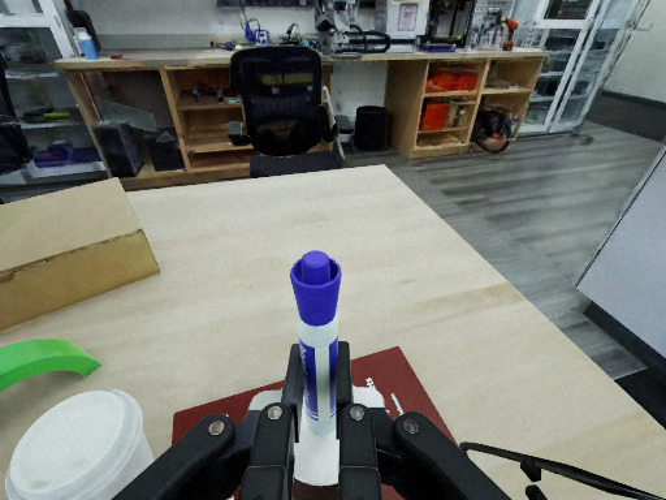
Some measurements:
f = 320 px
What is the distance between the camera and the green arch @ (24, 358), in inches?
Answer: 12.4 inches
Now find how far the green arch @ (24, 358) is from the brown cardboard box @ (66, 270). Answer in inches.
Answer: 5.7 inches
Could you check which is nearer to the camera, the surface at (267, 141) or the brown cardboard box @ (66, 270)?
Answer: The brown cardboard box @ (66, 270)
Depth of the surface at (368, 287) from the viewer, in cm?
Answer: 49.5 centimetres
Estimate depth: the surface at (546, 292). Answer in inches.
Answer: 68.0 inches
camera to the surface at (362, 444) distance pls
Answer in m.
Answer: 0.102 metres
